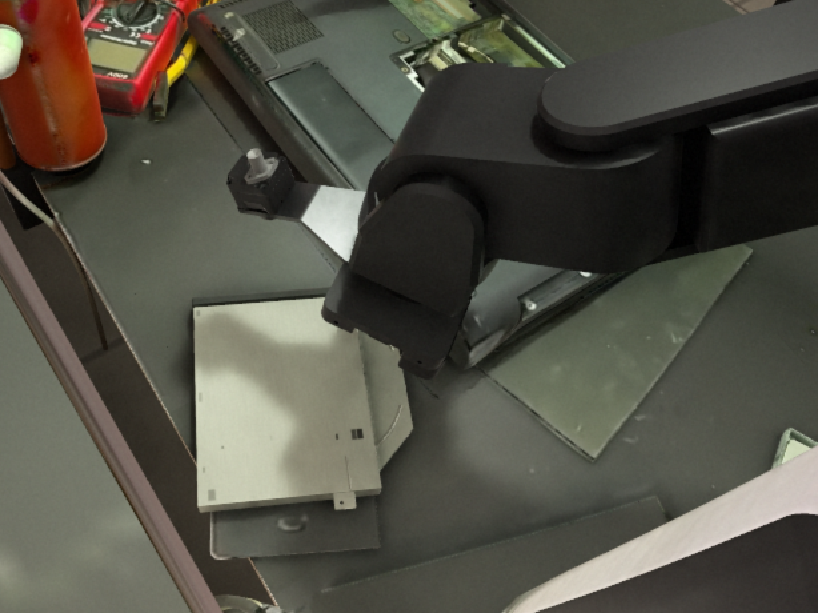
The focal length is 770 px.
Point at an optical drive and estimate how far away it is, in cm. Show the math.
Position in the image: (320, 408)
Endpoints: (300, 289), (306, 502)
Size in pixels = sqrt((306 - 300)**2 + (502 - 289)**2) = 213 px
Physical size ~ 13.4 cm
Depth = focal length * physical size / size in pixels = 770 * 13.4 / 213 = 48.4 cm
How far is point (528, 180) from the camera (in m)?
0.282
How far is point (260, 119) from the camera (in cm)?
58.5
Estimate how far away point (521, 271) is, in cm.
48.8
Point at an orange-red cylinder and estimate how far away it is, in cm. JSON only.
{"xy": [65, 119], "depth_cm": 51.4}
